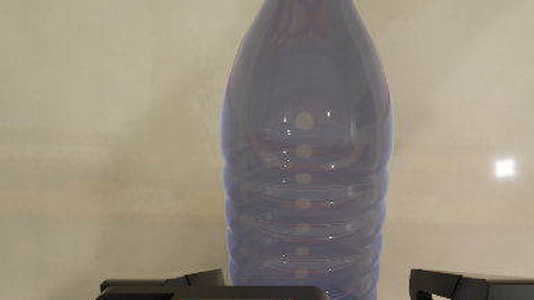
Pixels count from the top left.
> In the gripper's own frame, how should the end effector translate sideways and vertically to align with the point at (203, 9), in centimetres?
Shift 5.5 cm left and 13.1 cm up.
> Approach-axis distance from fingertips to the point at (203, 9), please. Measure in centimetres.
The point at (203, 9): 2.8 cm.
